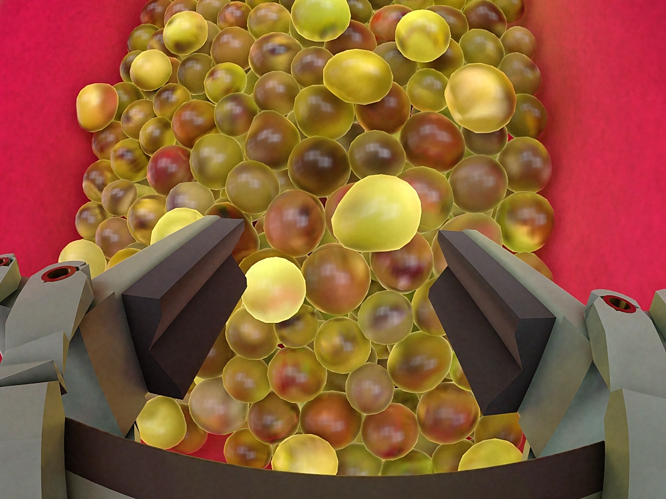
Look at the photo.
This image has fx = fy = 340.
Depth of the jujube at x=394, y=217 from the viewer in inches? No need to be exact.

5 inches

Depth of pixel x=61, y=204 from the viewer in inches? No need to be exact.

7 inches

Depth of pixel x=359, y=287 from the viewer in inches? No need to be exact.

7 inches

